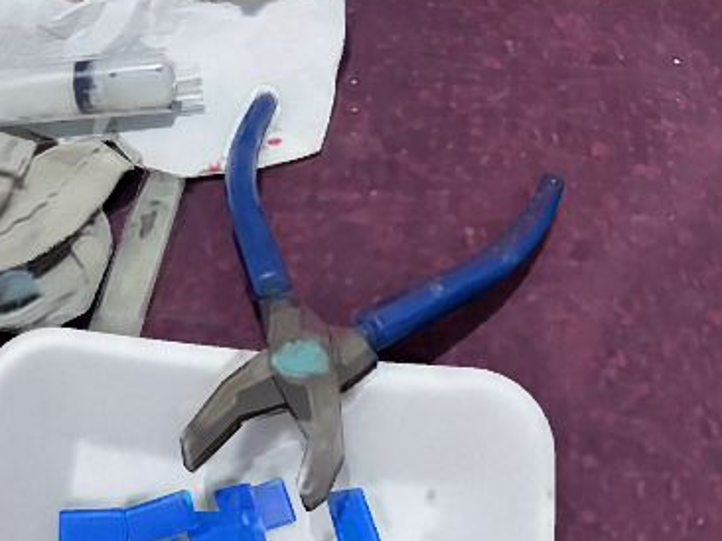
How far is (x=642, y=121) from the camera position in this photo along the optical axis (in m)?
0.25

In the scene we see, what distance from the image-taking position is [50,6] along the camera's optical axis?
0.25 metres

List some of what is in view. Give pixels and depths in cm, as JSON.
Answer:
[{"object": "bright blue tile", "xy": [166, 524], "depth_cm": 17.2}, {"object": "blue handled pliers", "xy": [285, 372], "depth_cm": 17.1}]

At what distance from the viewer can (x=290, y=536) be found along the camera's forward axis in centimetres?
17.7

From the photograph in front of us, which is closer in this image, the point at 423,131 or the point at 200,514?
the point at 200,514

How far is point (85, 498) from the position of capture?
0.592 ft

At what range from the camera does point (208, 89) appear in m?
0.25

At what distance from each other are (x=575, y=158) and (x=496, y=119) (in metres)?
0.03

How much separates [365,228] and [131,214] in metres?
0.08

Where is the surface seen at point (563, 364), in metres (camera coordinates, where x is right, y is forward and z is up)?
(0.060, 0.203, -0.029)

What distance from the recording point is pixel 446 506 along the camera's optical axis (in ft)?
0.58

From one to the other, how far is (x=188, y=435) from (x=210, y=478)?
0.092 ft

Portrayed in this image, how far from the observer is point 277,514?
17.7cm

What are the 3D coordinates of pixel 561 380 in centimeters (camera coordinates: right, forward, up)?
(5.9, 20.1, -3.3)

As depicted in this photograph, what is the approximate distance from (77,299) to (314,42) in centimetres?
13.3

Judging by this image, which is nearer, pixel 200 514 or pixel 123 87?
pixel 200 514

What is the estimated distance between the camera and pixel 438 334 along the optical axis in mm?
208

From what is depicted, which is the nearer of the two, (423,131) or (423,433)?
(423,433)
